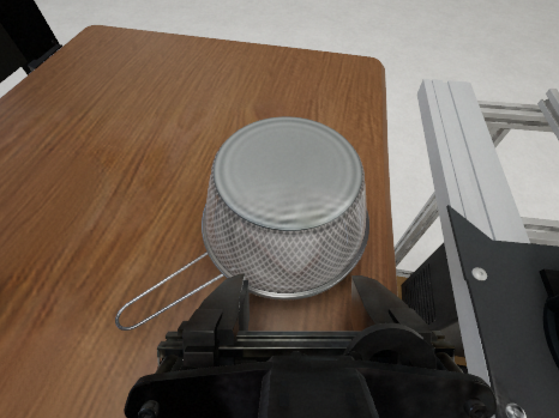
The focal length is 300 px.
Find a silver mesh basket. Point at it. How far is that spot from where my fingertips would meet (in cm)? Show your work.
Where the fingertips would meet: at (299, 299), depth ≈ 15.1 cm
Silver mesh basket: at (307, 234), depth ≈ 14.0 cm
Forward = object depth − fingertip depth = 14.0 − 15.1 = -1.1 cm
Right of the fingertips ≈ 0.3 cm
Down from the fingertips ≈ -3.5 cm
Distance = √(forward² + right² + down²) = √((-1.1)² + 0.3² + (-3.5)²) = 3.7 cm
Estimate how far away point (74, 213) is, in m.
0.24
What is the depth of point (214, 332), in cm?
9.9
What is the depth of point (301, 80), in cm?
35.3
